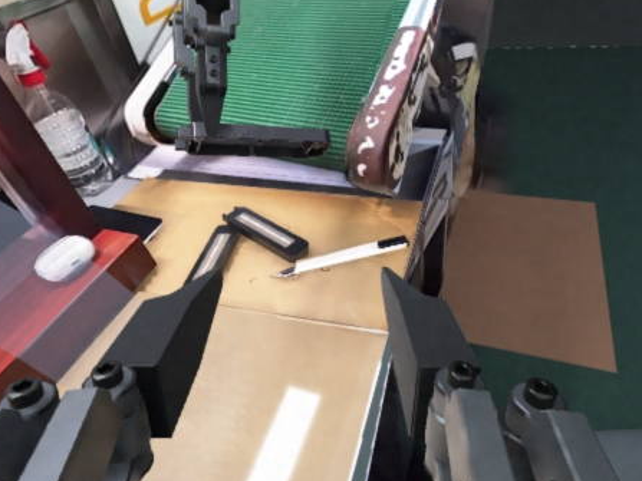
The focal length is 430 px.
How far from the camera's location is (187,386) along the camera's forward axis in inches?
4.24

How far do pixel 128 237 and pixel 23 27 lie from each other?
33.9 centimetres

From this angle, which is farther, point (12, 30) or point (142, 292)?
point (12, 30)

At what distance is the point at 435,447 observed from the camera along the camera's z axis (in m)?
0.084

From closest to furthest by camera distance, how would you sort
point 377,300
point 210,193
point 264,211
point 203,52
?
point 203,52 < point 377,300 < point 264,211 < point 210,193

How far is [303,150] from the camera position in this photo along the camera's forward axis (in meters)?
0.375

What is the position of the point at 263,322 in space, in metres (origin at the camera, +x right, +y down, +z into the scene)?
(-0.057, 0.081, 0.430)

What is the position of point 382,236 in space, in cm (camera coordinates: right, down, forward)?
(7.2, -0.5, 50.5)

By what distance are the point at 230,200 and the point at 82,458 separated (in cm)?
55.6

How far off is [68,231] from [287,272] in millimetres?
248

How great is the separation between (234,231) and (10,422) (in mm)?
467

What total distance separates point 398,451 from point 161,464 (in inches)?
25.36

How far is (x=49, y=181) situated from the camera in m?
0.457

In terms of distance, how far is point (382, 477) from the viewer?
99.7cm

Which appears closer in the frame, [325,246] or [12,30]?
[325,246]

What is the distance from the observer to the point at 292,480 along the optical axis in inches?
12.55

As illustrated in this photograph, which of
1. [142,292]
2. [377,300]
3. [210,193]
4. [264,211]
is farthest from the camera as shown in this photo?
[210,193]

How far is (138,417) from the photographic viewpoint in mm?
84

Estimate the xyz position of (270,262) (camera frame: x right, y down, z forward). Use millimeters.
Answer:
(-58, 25, 500)

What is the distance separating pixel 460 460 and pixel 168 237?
0.544 metres

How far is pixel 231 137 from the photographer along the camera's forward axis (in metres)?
0.320

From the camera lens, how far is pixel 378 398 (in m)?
0.355
